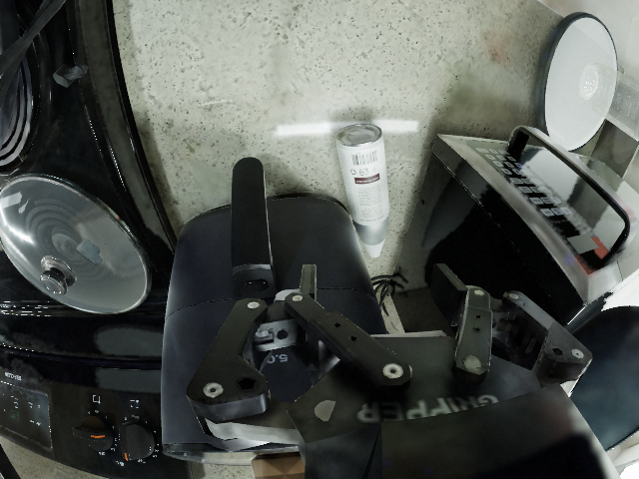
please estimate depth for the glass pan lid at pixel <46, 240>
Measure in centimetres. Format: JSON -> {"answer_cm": 21.6}
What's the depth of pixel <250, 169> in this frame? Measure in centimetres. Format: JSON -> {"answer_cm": 26.8}
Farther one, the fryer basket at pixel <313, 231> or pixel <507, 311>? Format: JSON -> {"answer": "fryer basket at pixel <313, 231>"}
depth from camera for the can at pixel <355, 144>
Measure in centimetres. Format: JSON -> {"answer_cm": 27.3}
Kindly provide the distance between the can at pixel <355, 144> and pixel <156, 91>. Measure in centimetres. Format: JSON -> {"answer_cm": 22.5}
